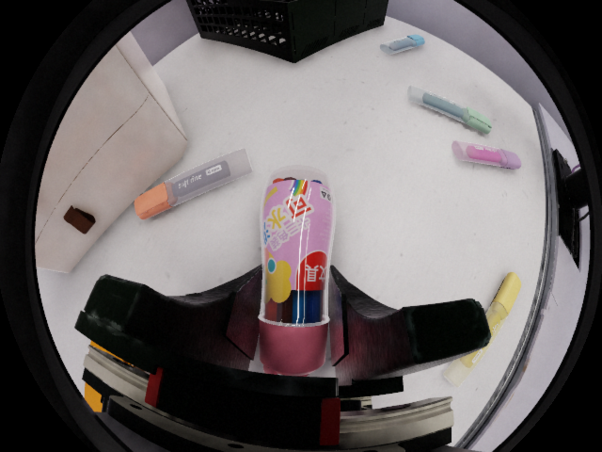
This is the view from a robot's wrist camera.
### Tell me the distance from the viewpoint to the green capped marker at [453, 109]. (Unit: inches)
6.9 inches

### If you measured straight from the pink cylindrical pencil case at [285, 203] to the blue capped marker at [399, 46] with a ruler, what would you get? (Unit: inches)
12.3 inches

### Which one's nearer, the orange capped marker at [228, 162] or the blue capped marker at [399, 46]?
the orange capped marker

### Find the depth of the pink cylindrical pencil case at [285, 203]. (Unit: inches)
4.6 inches

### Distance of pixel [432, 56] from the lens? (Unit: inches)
9.0 inches

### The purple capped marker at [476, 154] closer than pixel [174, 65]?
yes

